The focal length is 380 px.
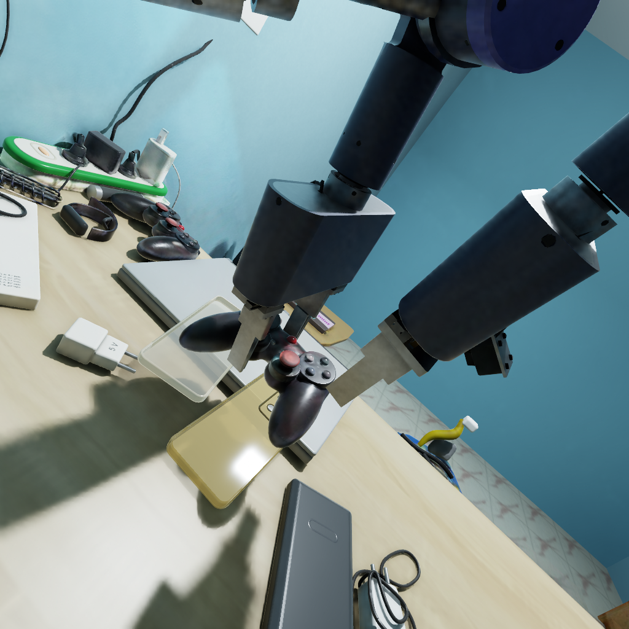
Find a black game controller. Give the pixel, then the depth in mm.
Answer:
[281, 355], 349 mm

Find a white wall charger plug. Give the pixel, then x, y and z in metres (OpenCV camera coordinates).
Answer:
[91, 344], at (-0.208, 0.028, 0.350)

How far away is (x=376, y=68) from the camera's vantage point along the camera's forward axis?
0.251 m

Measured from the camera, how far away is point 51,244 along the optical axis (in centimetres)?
45.5

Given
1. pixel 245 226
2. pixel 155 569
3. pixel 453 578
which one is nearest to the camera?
pixel 155 569

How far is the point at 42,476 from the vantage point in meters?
0.267

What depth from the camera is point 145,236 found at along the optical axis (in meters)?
0.607

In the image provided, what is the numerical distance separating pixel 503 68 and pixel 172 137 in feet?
2.454

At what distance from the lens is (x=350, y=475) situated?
478 mm

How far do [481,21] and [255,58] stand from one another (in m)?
0.795

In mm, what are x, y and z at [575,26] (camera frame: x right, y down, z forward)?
(123, -137, 178)

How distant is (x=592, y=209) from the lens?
19.4 cm

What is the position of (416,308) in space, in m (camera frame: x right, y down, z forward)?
(0.054, -0.003, 0.199)

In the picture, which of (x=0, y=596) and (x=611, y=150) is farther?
(x=0, y=596)

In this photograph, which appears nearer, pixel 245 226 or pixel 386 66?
pixel 386 66

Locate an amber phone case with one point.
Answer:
(223, 470)

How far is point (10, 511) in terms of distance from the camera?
0.791ft

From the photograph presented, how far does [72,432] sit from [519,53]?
38.7 centimetres

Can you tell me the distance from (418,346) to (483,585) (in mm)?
443

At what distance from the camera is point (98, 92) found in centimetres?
59.2

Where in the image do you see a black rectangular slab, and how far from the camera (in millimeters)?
(317, 526), 362 millimeters
